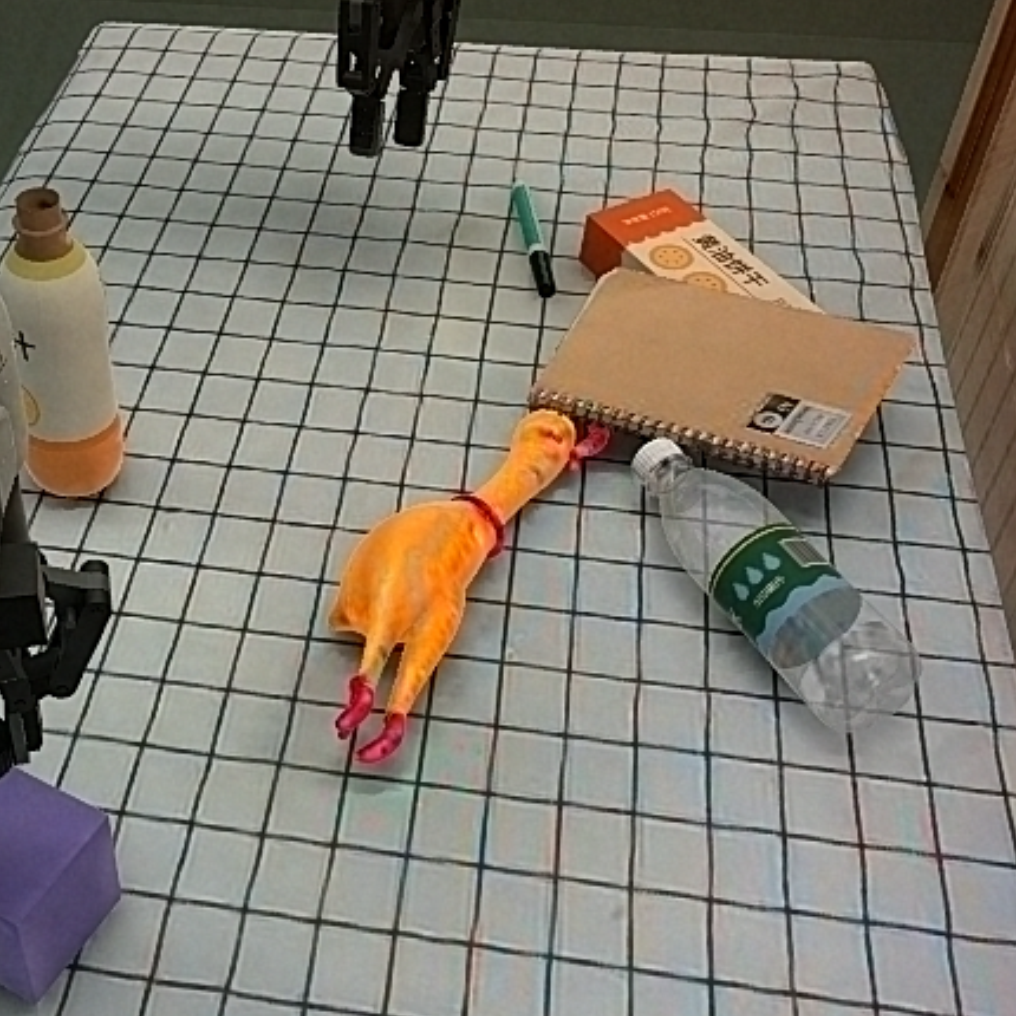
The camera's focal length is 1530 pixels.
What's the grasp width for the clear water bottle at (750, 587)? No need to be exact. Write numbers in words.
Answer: Six centimetres
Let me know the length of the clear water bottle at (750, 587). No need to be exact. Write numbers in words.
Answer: Twenty-one centimetres
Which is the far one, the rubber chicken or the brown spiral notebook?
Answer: The brown spiral notebook
